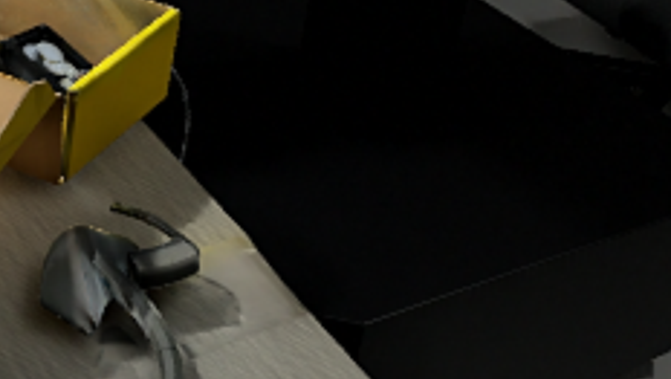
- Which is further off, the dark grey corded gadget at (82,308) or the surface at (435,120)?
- The surface at (435,120).
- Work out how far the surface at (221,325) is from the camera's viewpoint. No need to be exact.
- 61 cm.
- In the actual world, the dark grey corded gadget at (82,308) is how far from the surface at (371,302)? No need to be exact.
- 58 cm.
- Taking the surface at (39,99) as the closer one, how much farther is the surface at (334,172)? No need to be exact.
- 70 cm.
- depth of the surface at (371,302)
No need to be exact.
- 115 cm.
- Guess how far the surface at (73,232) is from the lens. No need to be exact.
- 62 cm.
